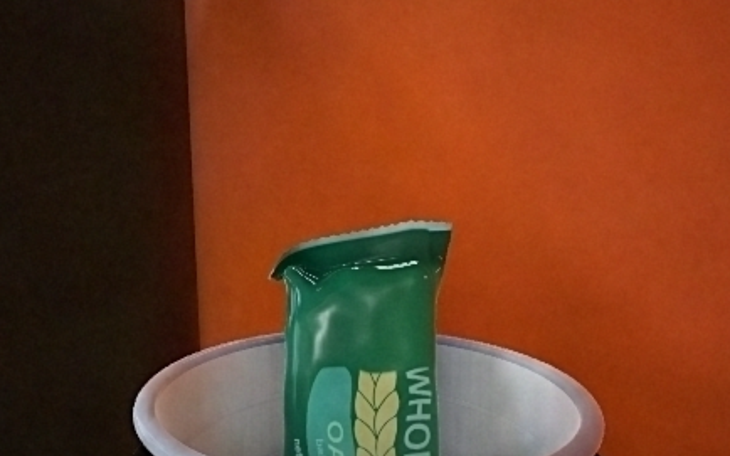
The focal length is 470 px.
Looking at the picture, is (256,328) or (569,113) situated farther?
(256,328)

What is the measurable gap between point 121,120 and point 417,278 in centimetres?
37.8

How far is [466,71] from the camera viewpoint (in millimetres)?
194

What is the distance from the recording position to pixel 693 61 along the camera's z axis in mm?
135

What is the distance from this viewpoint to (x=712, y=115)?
0.437 feet

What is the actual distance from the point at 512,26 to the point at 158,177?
35.8 centimetres

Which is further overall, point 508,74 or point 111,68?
point 111,68

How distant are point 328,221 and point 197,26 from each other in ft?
0.827

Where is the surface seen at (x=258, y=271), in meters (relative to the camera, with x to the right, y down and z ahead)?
(-0.083, 0.034, 0.360)

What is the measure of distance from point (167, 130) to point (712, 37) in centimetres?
41.4

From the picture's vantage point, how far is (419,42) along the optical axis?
0.697 feet

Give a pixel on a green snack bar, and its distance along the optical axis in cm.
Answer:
(359, 397), 11.5 cm

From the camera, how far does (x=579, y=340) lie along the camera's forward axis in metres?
0.169

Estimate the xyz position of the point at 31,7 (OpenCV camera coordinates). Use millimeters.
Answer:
(-262, -173, 356)

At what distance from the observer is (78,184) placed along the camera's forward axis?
0.391 metres

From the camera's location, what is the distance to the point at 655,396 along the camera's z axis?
0.498ft

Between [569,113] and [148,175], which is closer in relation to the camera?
[569,113]

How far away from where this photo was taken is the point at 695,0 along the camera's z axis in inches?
5.25
